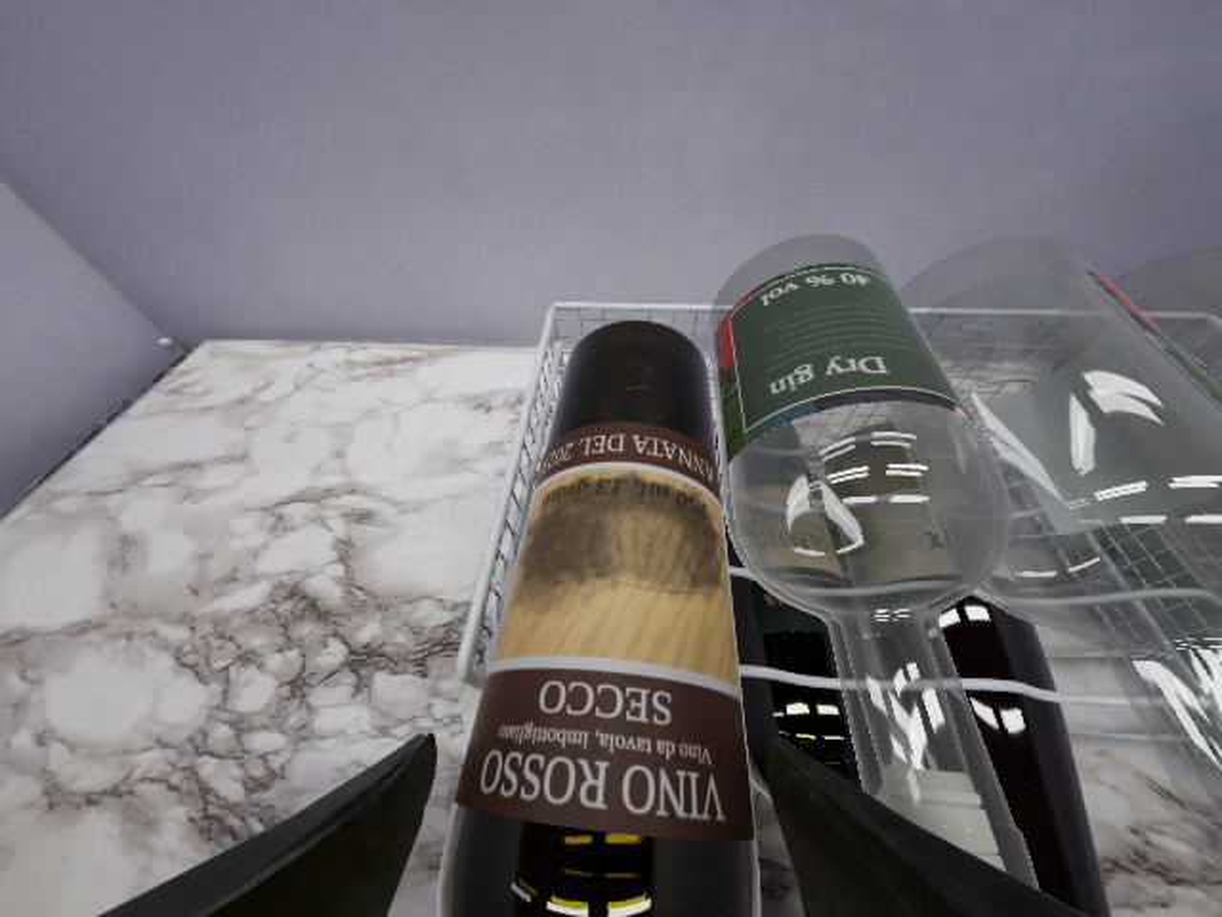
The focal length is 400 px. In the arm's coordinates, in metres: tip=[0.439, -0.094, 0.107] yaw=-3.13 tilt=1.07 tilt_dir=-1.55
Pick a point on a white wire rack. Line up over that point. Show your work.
White wire rack: pixel (470, 631)
Going straight down, the gripper lands at: (607, 735)
Offset right in the image ~ -0.043 m
Offset up in the image ~ 0.025 m
Image right, in the arm's axes = (cos(yaw), sin(yaw)) = (cos(-3.13), sin(-3.13)) = (-1.000, -0.012)
Image up, in the arm's axes = (-sin(yaw), cos(yaw)) = (0.012, -1.000)
Move = offset right * image right + offset up * image up = -0.043 * (-1.000, -0.012) + 0.025 * (0.012, -1.000) = (0.043, -0.024) m
Goal = tip + move = (0.439, -0.094) + (0.043, -0.024) = (0.482, -0.118) m
Length of the move = sqrt(0.043**2 + (-0.024)**2) = 0.049 m
Already lined up (within 0.02 m)? 0.049 >= 0.02, so no
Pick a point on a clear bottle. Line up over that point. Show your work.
Clear bottle: pixel (827, 426)
Going straight down, the gripper lands at: (607, 735)
Offset right in the image ~ 0.072 m
Offset up in the image ~ 0.077 m
Image right, in the arm's axes = (cos(yaw), sin(yaw)) = (cos(-3.13), sin(-3.13)) = (-1.000, -0.012)
Image up, in the arm's axes = (-sin(yaw), cos(yaw)) = (0.012, -1.000)
Move = offset right * image right + offset up * image up = 0.072 * (-1.000, -0.012) + 0.077 * (0.012, -1.000) = (-0.071, -0.078) m
Goal = tip + move = (0.439, -0.094) + (-0.071, -0.078) = (0.368, -0.172) m
Length of the move = sqrt((-0.071)**2 + (-0.078)**2) = 0.105 m
Already lined up (within 0.02 m)? 0.105 >= 0.02, so no
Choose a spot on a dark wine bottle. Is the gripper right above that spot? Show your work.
Dark wine bottle: pixel (613, 562)
Going straight down, the gripper lands at: (607, 735)
Offset right in the image ~ 0.003 m
Offset up in the image ~ 0.035 m
Image right, in the arm's axes = (cos(yaw), sin(yaw)) = (cos(-3.13), sin(-3.13)) = (-1.000, -0.012)
Image up, in the arm's axes = (-sin(yaw), cos(yaw)) = (0.012, -1.000)
Move = offset right * image right + offset up * image up = 0.003 * (-1.000, -0.012) + 0.035 * (0.012, -1.000) = (-0.003, -0.035) m
Goal = tip + move = (0.439, -0.094) + (-0.003, -0.035) = (0.436, -0.129) m
Length of the move = sqrt((-0.003)**2 + (-0.035)**2) = 0.035 m
Lined up (within 0.02 m)? 0.035 >= 0.02, so no
